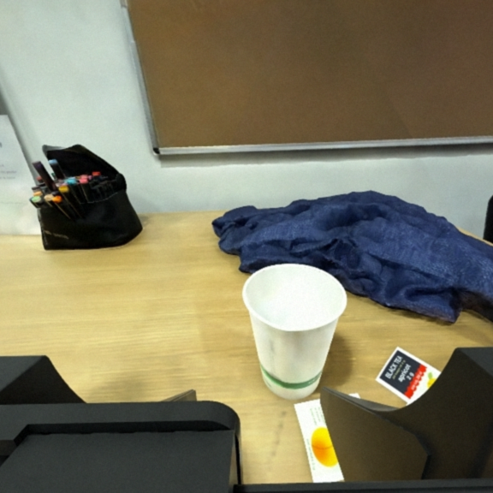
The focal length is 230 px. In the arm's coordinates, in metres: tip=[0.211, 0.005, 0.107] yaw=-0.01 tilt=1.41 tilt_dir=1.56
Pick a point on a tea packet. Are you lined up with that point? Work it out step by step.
Tea packet: at (411, 371)
Going straight down, the gripper lands at: (262, 464)
Error right in the picture: about 0.157 m
Error up in the picture: about 0.071 m
Picture right, in the arm's axes = (cos(yaw), sin(yaw)) = (cos(-0.01), sin(-0.01)) = (1.000, -0.010)
Picture up, in the arm's axes = (-sin(yaw), cos(yaw)) = (0.010, 1.000)
Move = error right * picture right + error up * picture up = 0.157 * (1.000, -0.010) + 0.071 * (0.010, 1.000) = (0.158, 0.069) m
New position = tip + move = (0.211, 0.005) + (0.158, 0.069) = (0.369, 0.074) m
Length of the move = sqrt(0.158^2 + 0.069^2) = 0.172 m
Lined up (within 0.02 m)? 0.172 >= 0.02, so no
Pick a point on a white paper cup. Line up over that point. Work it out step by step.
White paper cup: at (278, 305)
Going straight down, the gripper lands at: (262, 464)
Error right in the picture: about 0.022 m
Error up in the picture: about 0.114 m
Picture right, in the arm's axes = (cos(yaw), sin(yaw)) = (cos(-0.01), sin(-0.01)) = (1.000, -0.010)
Picture up, in the arm's axes = (-sin(yaw), cos(yaw)) = (0.010, 1.000)
Move = error right * picture right + error up * picture up = 0.022 * (1.000, -0.010) + 0.114 * (0.010, 1.000) = (0.023, 0.114) m
New position = tip + move = (0.211, 0.005) + (0.023, 0.114) = (0.234, 0.119) m
Length of the move = sqrt(0.023^2 + 0.114^2) = 0.116 m
Already lined up (within 0.02 m)? 0.116 >= 0.02, so no
